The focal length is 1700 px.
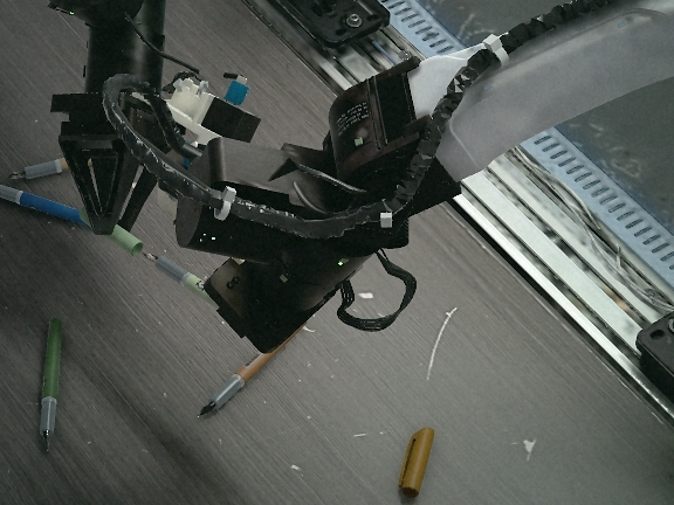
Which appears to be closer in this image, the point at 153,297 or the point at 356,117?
the point at 356,117

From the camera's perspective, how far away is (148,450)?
1.283m

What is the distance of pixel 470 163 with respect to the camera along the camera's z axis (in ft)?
3.340

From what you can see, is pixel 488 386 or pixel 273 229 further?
pixel 488 386

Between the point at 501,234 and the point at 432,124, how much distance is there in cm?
46.3

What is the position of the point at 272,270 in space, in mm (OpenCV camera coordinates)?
(-43, 12, 1119)

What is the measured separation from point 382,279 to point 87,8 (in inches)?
13.46

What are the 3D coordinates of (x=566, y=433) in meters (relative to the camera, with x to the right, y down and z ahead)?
(0.176, 0.139, 1.304)

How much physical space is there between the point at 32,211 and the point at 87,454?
259 mm

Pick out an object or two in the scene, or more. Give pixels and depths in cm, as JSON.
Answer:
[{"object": "brown pen cap", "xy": [414, 450], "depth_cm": 127.4}, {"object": "green pen cap", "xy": [137, 246], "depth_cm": 129.7}, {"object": "pale green pen", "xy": [194, 283], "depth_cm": 126.0}, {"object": "tan pen", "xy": [36, 171], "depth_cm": 146.1}, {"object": "blue pen", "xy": [49, 203], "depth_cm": 143.4}]

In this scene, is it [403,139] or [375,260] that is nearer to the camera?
[403,139]

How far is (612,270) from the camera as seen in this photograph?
1413 millimetres

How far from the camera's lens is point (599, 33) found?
3.190ft

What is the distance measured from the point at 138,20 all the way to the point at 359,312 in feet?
0.966

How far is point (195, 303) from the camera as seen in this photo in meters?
1.380

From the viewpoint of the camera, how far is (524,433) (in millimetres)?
1302

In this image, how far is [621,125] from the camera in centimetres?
152.8

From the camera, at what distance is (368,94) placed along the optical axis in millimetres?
1033
